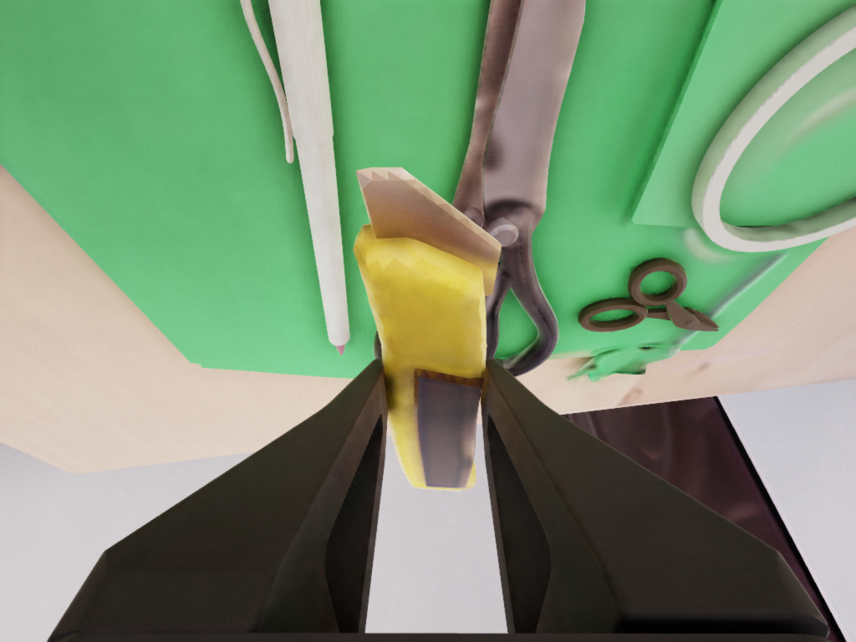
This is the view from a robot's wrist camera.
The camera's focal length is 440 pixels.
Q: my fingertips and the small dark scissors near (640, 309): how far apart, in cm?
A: approximately 12.9 centimeters
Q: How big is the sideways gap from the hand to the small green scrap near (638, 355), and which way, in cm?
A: right: 11.6 centimeters
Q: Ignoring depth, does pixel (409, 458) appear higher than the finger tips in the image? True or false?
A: false
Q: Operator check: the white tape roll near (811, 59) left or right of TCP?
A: right
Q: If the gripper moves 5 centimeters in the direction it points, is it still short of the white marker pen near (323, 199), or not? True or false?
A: false
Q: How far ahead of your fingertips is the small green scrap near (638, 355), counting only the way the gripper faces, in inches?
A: approximately 4.3 inches
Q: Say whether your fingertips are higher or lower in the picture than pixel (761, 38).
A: lower
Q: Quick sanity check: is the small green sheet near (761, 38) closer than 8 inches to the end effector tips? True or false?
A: true
